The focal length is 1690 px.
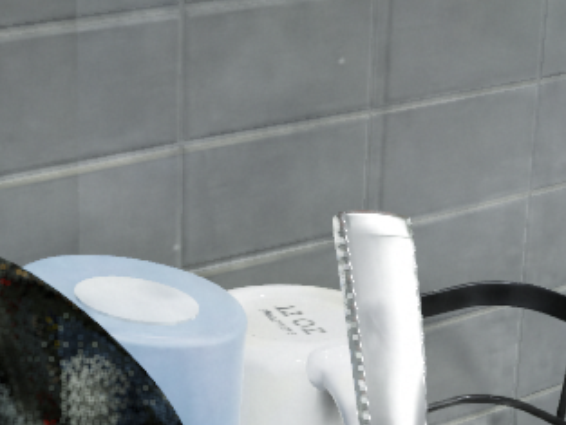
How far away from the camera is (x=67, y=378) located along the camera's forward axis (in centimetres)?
33.3

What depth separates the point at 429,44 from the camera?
663 millimetres

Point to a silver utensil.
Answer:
(391, 349)

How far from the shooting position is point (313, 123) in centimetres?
63.2

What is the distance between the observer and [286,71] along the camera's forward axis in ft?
2.023

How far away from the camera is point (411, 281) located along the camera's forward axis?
35.5 centimetres

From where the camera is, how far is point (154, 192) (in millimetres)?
588

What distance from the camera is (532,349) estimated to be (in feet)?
2.471

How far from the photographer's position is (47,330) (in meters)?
0.330
